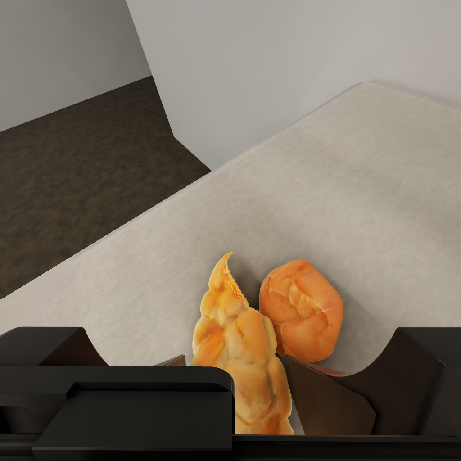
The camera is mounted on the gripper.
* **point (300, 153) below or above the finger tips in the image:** above
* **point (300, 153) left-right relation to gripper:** right
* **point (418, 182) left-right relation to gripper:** right
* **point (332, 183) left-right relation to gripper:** right
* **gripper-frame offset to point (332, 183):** right: 13.8cm / up: 12.8cm / forward: 15.6cm
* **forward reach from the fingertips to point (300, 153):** 20.4cm
